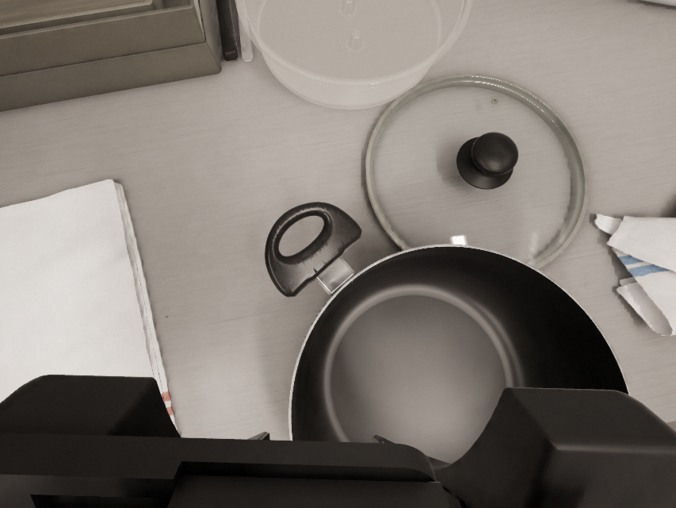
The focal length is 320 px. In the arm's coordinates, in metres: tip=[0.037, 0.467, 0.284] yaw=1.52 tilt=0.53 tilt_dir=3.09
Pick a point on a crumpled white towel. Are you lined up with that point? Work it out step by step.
Crumpled white towel: at (675, 304)
Spot straight below the gripper: (320, 371)
Error right in the picture ≈ 0.344 m
Error up in the picture ≈ 0.076 m
Picture right, in the arm's axes = (cos(yaw), sin(yaw)) = (cos(1.52), sin(1.52)) = (0.051, 0.999)
Picture up, in the arm's axes = (-sin(yaw), cos(yaw)) = (-0.999, 0.051)
Move = error right × picture right + error up × picture up = 0.344 × (0.051, 0.999) + 0.076 × (-0.999, 0.051) = (-0.058, 0.348) m
Target = tip + move = (0.037, 0.467) + (-0.058, 0.348) = (-0.021, 0.815) m
Distance to move = √((-0.058)² + 0.348²) = 0.353 m
Lined up (within 0.02 m)? 0.353 ≥ 0.02, so no
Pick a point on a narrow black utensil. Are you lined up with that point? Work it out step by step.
Narrow black utensil: at (228, 51)
Spot straight below the gripper: (320, 371)
Error right in the picture ≈ -0.119 m
Error up in the picture ≈ 0.362 m
Picture right, in the arm's axes = (cos(yaw), sin(yaw)) = (cos(1.52), sin(1.52)) = (0.051, 0.999)
Picture up, in the arm's axes = (-sin(yaw), cos(yaw)) = (-0.999, 0.051)
Move = error right × picture right + error up × picture up = -0.119 × (0.051, 0.999) + 0.362 × (-0.999, 0.051) = (-0.368, -0.100) m
Target = tip + move = (0.037, 0.467) + (-0.368, -0.100) = (-0.331, 0.367) m
Distance to move = √((-0.368)² + (-0.100)²) = 0.381 m
Lined up (within 0.02 m)? 0.381 ≥ 0.02, so no
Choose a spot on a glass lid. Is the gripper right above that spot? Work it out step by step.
Glass lid: at (524, 198)
Spot straight below the gripper: (320, 371)
Error right in the picture ≈ 0.208 m
Error up in the picture ≈ 0.181 m
Picture right, in the arm's axes = (cos(yaw), sin(yaw)) = (cos(1.52), sin(1.52)) = (0.051, 0.999)
Picture up, in the arm's axes = (-sin(yaw), cos(yaw)) = (-0.999, 0.051)
Move = error right × picture right + error up × picture up = 0.208 × (0.051, 0.999) + 0.181 × (-0.999, 0.051) = (-0.170, 0.217) m
Target = tip + move = (0.037, 0.467) + (-0.170, 0.217) = (-0.133, 0.684) m
Distance to move = √((-0.170)² + 0.217²) = 0.276 m
Lined up (within 0.02 m)? 0.276 ≥ 0.02, so no
